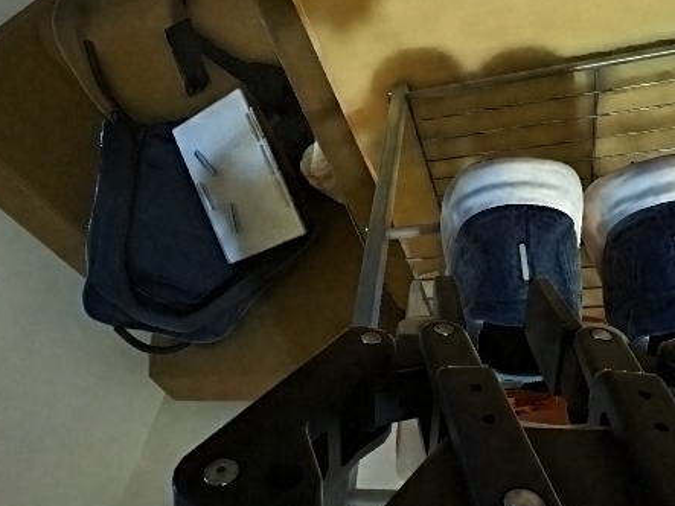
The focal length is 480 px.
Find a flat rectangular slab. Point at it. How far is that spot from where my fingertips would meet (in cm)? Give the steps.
Where the fingertips would meet: at (490, 301), depth ≈ 16.9 cm
Flat rectangular slab: at (244, 156), depth ≈ 92.8 cm
Ahead = object depth - fingertip depth = 92.8 - 16.9 = 75.9 cm
Right of the fingertips ≈ -32.2 cm
Down from the fingertips ≈ -15.8 cm
Distance = √(ahead² + right² + down²) = √(75.9² + (-32.2)² + (-15.8)²) = 83.9 cm
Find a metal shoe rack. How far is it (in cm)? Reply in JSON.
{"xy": [377, 262], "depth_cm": 37.0}
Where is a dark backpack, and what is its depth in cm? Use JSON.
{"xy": [153, 218], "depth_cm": 92.1}
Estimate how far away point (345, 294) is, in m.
0.98
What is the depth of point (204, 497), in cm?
7.3
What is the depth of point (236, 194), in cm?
95.2
